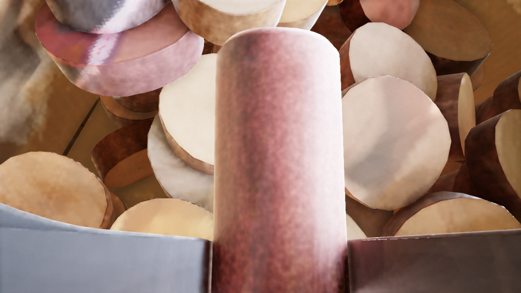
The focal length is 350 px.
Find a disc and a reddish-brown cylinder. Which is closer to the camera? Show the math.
Disc: pixel (393, 157), depth ≈ 16.2 cm
Reddish-brown cylinder: pixel (273, 67), depth ≈ 7.6 cm
Depths: 7.6 < 16.2
Closer: reddish-brown cylinder
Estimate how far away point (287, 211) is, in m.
0.070
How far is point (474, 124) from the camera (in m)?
0.234
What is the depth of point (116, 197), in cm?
22.7
